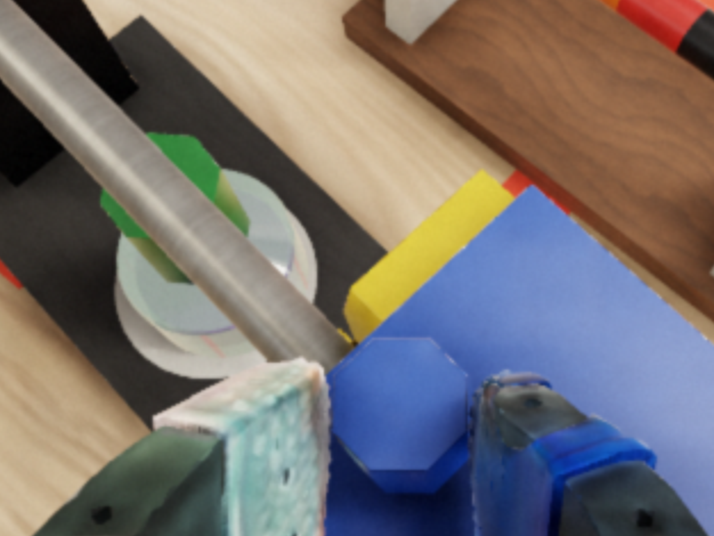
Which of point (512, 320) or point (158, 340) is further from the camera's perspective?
point (158, 340)

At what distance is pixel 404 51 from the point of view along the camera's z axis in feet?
0.876

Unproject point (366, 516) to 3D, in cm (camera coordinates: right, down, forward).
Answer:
(0.1, 3.4, 12.4)

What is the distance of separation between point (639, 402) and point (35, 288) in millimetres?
180

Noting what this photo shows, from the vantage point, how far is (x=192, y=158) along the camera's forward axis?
19.8 cm

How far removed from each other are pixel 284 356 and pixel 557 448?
73 millimetres

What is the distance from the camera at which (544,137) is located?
9.93 inches

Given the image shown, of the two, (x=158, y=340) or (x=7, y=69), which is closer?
(x=7, y=69)

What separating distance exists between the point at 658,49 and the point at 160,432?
0.213 meters

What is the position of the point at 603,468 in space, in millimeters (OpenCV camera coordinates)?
(22, 18, 81)

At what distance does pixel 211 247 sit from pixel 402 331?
0.041 m

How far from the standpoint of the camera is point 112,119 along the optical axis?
0.554 feet

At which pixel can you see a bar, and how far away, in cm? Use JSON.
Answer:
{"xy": [124, 142], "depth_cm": 16.6}

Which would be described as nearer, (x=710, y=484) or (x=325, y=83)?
(x=710, y=484)

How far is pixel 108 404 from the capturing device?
25.1cm

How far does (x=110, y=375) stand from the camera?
0.243 meters

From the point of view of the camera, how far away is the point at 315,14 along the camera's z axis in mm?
287

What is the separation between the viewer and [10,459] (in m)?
0.249
